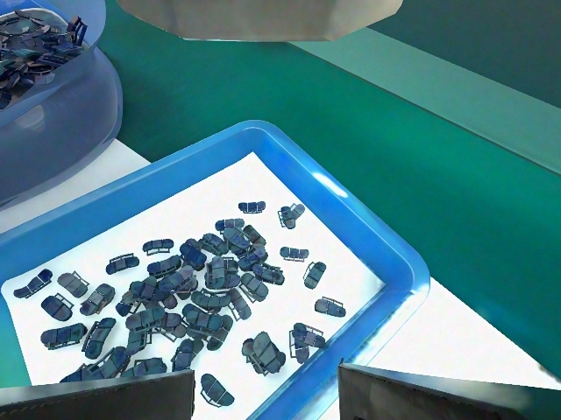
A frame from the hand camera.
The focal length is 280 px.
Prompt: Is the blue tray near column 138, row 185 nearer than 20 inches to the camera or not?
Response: Yep.

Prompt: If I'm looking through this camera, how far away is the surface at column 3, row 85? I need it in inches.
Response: The distance from the camera to the surface at column 3, row 85 is 9.7 inches.

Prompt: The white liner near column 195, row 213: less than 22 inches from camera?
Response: Yep.

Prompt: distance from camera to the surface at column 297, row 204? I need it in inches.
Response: Relative to the camera, the surface at column 297, row 204 sits at a depth of 12.1 inches.

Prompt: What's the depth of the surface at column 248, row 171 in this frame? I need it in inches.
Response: The surface at column 248, row 171 lies at roughly 13.0 inches from the camera.

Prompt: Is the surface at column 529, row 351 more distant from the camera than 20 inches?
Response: Nope.

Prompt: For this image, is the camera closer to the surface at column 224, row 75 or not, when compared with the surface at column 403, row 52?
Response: Yep.

